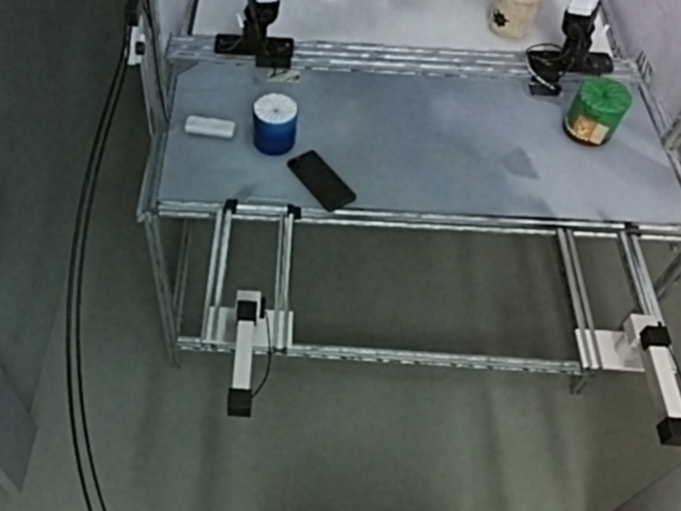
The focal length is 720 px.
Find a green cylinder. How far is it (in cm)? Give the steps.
Pixel: (599, 110)
Endpoints: (574, 98), (618, 125)
Span in the image = √((618 − 574)² + (125 − 98)²) = 52 px
Physical span ≈ 11.5 cm
Depth = focal length × physical span / span in the image = 720 × 11.5 / 52 = 159.2 cm
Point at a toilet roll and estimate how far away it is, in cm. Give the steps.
Pixel: (269, 123)
Endpoints: (274, 94), (274, 155)
Span in the image = 155 − 94 = 61 px
Physical span ≈ 13.7 cm
Depth = focal length × physical span / span in the image = 720 × 13.7 / 61 = 161.7 cm
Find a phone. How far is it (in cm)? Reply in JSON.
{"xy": [326, 186], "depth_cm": 158.1}
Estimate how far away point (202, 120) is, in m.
1.685
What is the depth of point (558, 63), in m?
1.796
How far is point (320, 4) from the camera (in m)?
1.984
